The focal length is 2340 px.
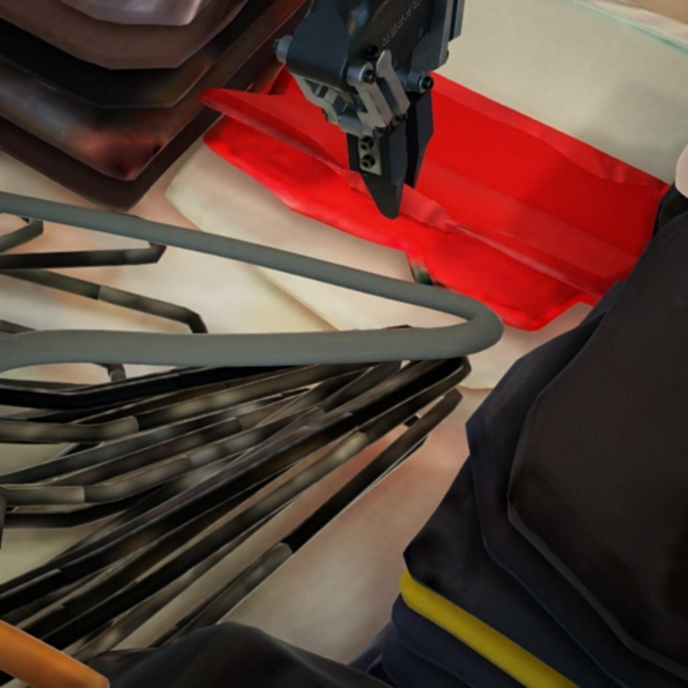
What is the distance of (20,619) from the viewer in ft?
2.608

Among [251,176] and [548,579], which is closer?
[548,579]

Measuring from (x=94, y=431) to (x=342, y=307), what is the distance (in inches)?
6.55

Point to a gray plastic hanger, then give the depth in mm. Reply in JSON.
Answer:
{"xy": [276, 352], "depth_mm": 857}

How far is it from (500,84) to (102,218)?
0.891 feet

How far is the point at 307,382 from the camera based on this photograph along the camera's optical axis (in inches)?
34.86

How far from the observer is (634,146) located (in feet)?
3.578

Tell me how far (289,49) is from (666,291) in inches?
6.78

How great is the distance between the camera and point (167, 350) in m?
0.846

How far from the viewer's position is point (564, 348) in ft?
2.630

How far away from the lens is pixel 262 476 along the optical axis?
0.829 m

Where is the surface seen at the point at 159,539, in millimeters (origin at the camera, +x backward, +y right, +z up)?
(-823, -65, -69)

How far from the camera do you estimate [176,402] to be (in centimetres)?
87.1

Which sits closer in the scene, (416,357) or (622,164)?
(416,357)

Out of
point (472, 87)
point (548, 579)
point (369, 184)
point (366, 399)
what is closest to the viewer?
point (548, 579)

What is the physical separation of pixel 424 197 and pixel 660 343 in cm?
20.7

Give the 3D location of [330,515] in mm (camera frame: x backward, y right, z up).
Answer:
(-862, -5, -63)

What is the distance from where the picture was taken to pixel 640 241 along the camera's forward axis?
1.021 metres

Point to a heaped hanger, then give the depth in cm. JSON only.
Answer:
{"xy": [153, 530], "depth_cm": 80.1}
